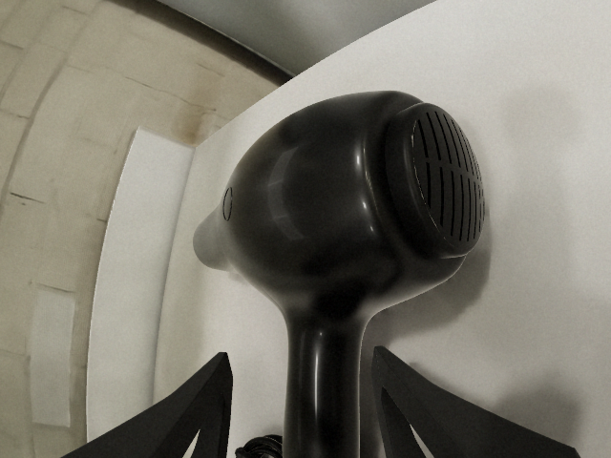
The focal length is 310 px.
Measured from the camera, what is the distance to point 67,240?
33.6 centimetres

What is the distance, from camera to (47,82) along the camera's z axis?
1.011 ft

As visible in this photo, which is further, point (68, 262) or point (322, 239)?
point (68, 262)

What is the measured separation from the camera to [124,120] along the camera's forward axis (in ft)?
1.301

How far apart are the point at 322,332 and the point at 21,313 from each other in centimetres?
42.6

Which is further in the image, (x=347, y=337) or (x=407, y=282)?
(x=347, y=337)

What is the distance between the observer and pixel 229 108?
20.74 inches

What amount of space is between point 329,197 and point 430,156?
1.11 inches

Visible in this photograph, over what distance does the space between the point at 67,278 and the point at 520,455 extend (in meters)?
0.469

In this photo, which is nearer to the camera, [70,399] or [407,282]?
[407,282]

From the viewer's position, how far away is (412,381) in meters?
0.070

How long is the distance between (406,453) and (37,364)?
0.461 m

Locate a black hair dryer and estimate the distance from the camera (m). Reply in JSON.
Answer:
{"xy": [392, 221], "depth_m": 0.075}

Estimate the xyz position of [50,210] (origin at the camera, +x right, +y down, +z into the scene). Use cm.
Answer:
(-34.7, -2.5, 32.0)

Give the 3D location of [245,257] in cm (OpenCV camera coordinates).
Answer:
(-2.2, 1.0, 11.1)

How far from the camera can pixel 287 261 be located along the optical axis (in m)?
0.093

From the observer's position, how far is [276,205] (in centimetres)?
8.9

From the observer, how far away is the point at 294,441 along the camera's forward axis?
0.369 ft
